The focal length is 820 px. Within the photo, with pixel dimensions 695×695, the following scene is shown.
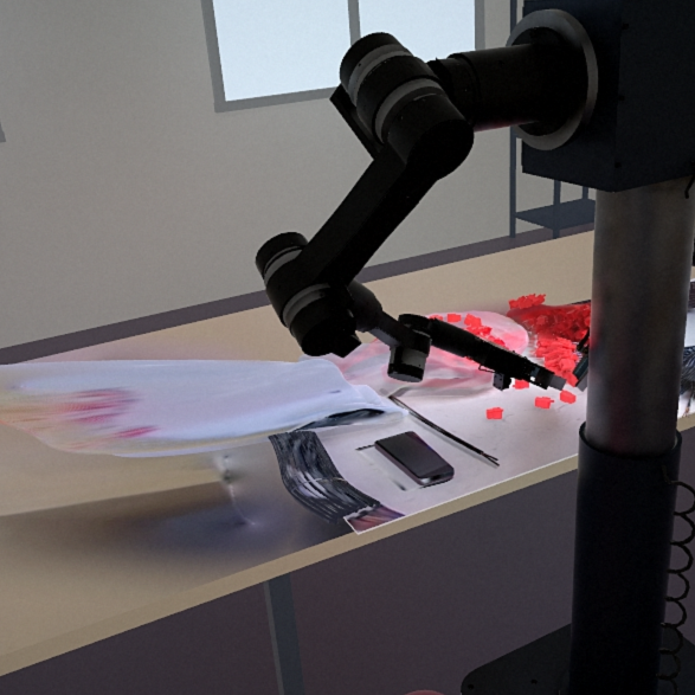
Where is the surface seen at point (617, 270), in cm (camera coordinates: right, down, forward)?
(38.2, -10.9, 116.4)

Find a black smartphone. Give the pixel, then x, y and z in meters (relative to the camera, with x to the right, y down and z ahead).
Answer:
(417, 463), at (0.124, 0.207, 1.463)

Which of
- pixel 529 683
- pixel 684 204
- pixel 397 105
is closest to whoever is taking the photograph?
pixel 397 105

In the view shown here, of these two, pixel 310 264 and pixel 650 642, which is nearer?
pixel 310 264

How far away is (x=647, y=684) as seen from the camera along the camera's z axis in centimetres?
144.2

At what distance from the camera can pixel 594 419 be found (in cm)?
128.5

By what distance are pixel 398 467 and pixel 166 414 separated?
1.557 feet

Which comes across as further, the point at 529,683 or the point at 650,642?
the point at 529,683

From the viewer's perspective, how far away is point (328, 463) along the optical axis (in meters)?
1.49

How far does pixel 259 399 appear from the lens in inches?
63.94

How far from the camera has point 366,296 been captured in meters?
1.16

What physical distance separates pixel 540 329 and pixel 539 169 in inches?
35.01

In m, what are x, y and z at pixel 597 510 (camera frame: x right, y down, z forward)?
(0.402, 0.263, 1.322)

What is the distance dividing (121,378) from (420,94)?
3.555 ft

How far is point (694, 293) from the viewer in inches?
81.89

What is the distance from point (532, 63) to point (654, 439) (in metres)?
0.61

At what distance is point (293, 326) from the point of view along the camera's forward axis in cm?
97.7

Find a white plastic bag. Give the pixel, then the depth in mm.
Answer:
(126, 420), 1604 mm

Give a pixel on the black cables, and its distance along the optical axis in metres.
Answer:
[334,497], 1.363 metres

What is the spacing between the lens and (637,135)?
100.4cm
